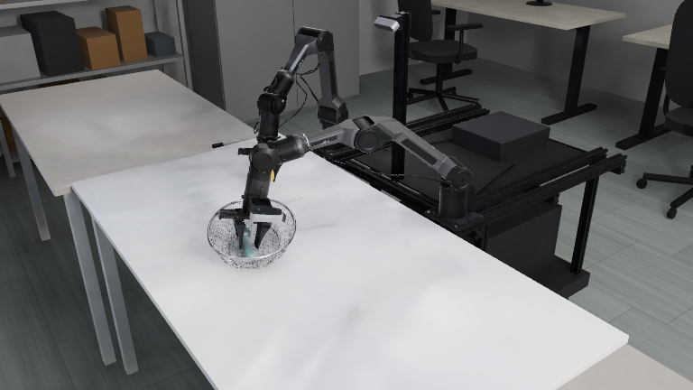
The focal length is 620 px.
(1) What is the distance between the camera and the silver wire mesh basket seen at [277, 252]? Measure in meters.
Solution: I'd estimate 1.42 m.
(2) Is the surface at [463, 241] further back in the scene than the surface at [403, 350]? Write 1 for yes and 0 for no.
Solution: 1
(3) Say the depth of the surface at [46, 154]. Measure in meters.
Solution: That's 2.16 m.
(4) Relative to the camera, is the surface at [452, 369] nearer than the surface at [325, 76]? Write 1 for yes and 0 for no.
Solution: 1
(5) the depth at the surface at [368, 208]? Measure in meters.
Solution: That's 1.75 m.
